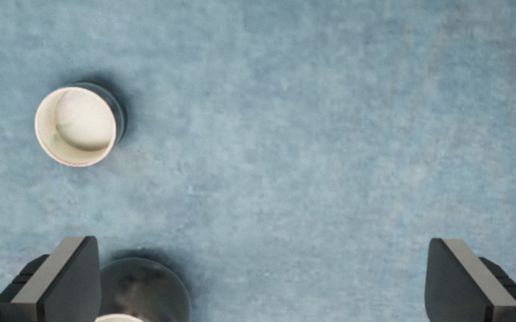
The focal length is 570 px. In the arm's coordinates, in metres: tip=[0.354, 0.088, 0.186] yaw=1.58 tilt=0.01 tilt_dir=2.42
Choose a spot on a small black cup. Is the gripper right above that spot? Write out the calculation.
Small black cup: pixel (96, 111)
Going straight down, the gripper lands at: (257, 99)
Gap right in the image ≈ -0.120 m
Gap up in the image ≈ -0.009 m
Image right, in the arm's axes = (cos(yaw), sin(yaw)) = (cos(1.58), sin(1.58)) = (-0.009, 1.000)
Image up, in the arm's axes = (-sin(yaw), cos(yaw)) = (-1.000, -0.009)
Move = gap right × image right + gap up × image up = -0.120 × (-0.009, 1.000) + (-0.009) × (-1.000, -0.009) = (0.010, -0.120) m
New position = tip + move = (0.354, 0.088) + (0.010, -0.120) = (0.364, -0.032) m
Distance to move = √(0.010² + (-0.120)²) = 0.120 m
Lined up (within 0.02 m)? 0.120 ≥ 0.02, so no
